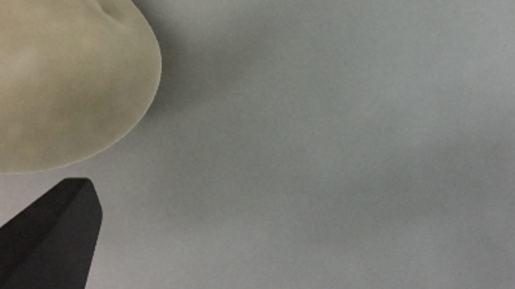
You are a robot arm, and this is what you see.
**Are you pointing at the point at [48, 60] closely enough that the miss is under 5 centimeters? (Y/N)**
N

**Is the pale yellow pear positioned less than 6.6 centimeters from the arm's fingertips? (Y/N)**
N

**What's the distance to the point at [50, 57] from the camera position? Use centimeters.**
14.7

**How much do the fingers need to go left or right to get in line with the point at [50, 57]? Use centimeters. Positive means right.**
-8.1

